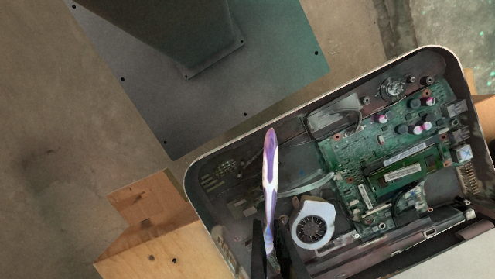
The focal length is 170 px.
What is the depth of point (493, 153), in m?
0.170
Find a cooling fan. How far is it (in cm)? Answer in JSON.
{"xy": [302, 223], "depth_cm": 18.7}
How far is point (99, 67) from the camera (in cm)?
87.2
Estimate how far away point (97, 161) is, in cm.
97.2
